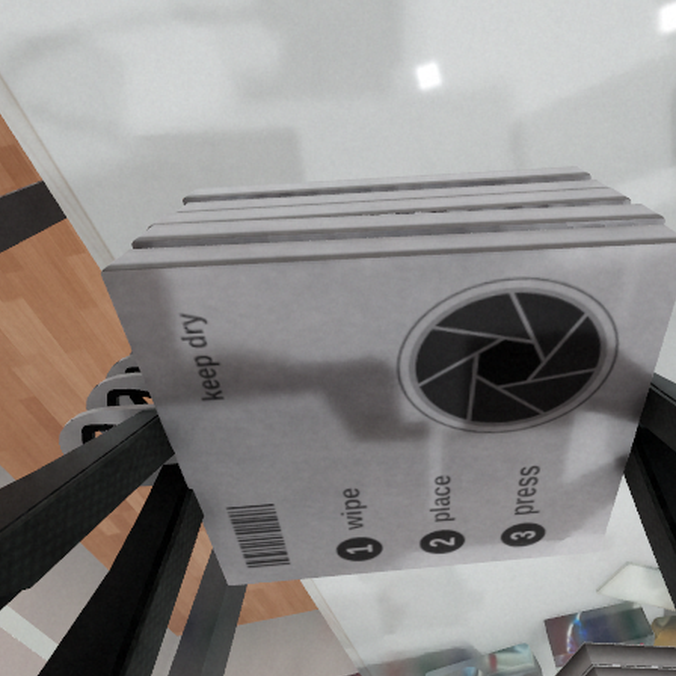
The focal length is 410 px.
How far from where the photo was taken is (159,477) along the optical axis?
0.340 feet

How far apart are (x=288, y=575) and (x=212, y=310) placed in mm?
78

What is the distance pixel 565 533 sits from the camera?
0.10 metres

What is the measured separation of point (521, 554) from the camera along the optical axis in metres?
0.11

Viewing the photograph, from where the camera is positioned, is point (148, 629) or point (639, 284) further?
point (148, 629)

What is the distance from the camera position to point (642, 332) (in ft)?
0.22

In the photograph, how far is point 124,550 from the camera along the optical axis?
9.8 centimetres

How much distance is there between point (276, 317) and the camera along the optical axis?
2.84 inches

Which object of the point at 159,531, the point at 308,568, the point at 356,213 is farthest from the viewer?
the point at 308,568

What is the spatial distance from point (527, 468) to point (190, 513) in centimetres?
7.1

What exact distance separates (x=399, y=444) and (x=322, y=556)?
42mm

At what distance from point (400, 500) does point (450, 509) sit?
0.01 m

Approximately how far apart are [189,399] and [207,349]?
12mm

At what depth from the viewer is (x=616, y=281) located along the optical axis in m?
0.06

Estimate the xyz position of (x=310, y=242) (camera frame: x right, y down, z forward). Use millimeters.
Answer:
(-4, -17, 70)

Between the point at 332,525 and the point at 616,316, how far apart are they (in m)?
0.08

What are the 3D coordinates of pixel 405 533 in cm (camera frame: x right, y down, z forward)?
(1.8, 4.4, 10.8)

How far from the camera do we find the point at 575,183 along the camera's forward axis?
0.08 meters

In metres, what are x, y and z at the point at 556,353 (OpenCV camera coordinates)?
(0.041, 0.002, 0.072)

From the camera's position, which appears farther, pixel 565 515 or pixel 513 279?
pixel 565 515

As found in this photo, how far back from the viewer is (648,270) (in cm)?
5.9

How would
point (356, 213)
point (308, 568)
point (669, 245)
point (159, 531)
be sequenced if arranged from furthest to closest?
point (308, 568) > point (159, 531) > point (356, 213) > point (669, 245)

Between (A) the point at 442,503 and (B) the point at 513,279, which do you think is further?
(A) the point at 442,503
